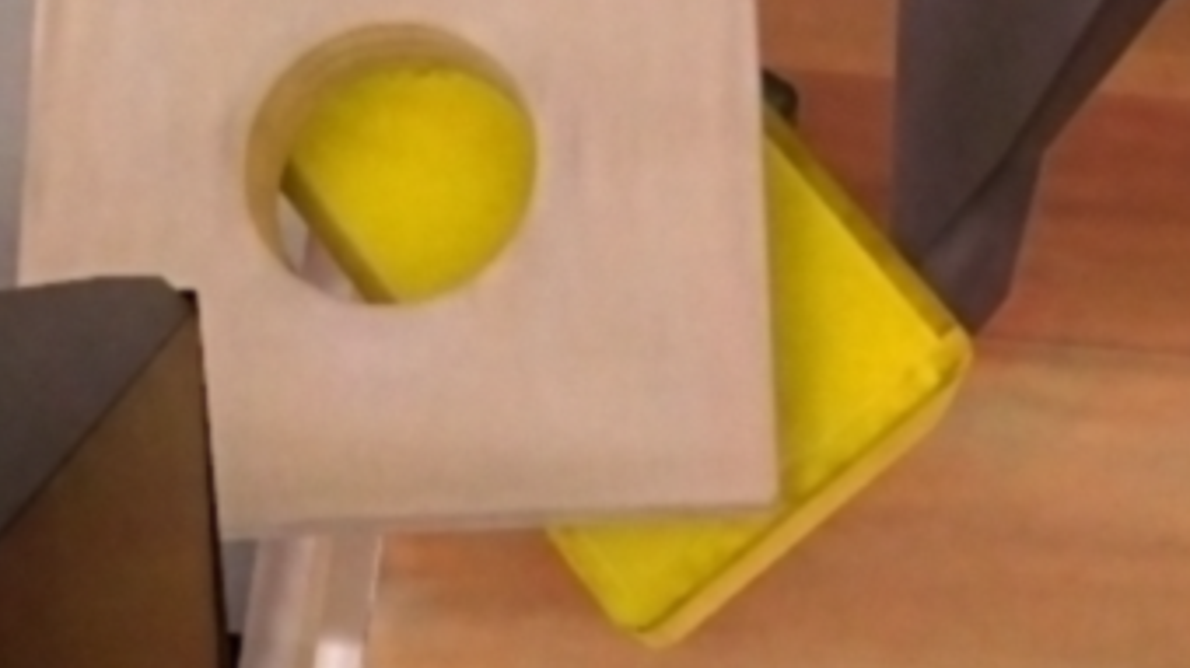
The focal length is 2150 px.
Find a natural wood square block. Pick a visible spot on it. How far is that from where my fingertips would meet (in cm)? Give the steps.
Where the fingertips would meet: at (924, 555), depth ≈ 8.3 cm
Natural wood square block: at (635, 1), depth ≈ 13.0 cm
Ahead = object depth - fingertip depth = 13.0 - 8.3 = 4.7 cm
Right of the fingertips ≈ -1.4 cm
Down from the fingertips ≈ -2.2 cm
Distance = √(ahead² + right² + down²) = √(4.7² + (-1.4)² + (-2.2)²) = 5.4 cm
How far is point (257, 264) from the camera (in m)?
0.125
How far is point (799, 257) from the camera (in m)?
0.136
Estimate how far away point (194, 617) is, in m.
0.075
